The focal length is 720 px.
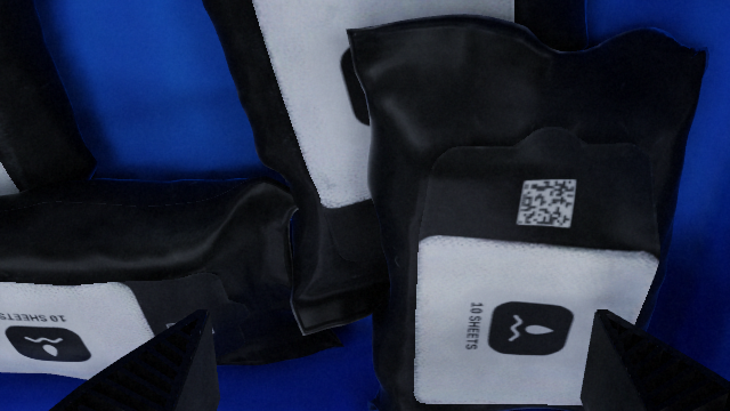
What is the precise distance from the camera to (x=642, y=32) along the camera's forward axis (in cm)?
16.6

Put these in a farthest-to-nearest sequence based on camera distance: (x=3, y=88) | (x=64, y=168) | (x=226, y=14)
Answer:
1. (x=64, y=168)
2. (x=3, y=88)
3. (x=226, y=14)

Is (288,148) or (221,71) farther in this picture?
(221,71)

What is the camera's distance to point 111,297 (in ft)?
0.659

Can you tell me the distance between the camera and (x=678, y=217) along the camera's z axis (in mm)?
210

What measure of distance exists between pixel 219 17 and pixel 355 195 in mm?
55

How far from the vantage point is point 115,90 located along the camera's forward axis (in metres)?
0.209

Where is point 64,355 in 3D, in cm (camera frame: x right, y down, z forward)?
(-9.3, 4.6, 22.1)

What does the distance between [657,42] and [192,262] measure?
0.430ft

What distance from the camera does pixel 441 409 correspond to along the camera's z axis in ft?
0.682

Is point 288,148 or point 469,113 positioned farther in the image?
point 288,148

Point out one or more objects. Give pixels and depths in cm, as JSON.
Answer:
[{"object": "black packet", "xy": [562, 193], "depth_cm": 15.9}]

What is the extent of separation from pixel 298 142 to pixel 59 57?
81 millimetres

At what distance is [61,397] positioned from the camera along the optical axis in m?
0.245

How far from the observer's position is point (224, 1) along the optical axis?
0.522ft

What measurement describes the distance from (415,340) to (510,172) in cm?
5.9

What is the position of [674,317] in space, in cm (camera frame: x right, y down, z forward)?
(10.1, 3.6, 23.2)

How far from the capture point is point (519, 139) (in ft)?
0.508
